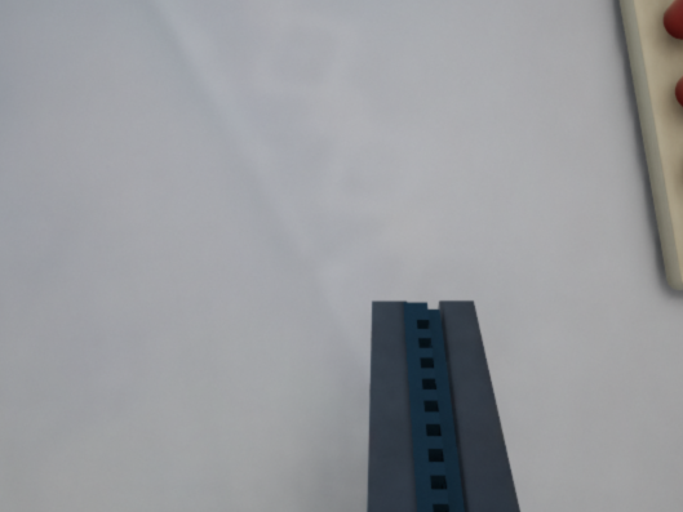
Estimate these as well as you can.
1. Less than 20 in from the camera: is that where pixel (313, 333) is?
Yes.
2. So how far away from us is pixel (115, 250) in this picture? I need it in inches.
Approx. 11.0 in.
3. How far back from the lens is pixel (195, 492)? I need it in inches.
Approx. 10.5 in.
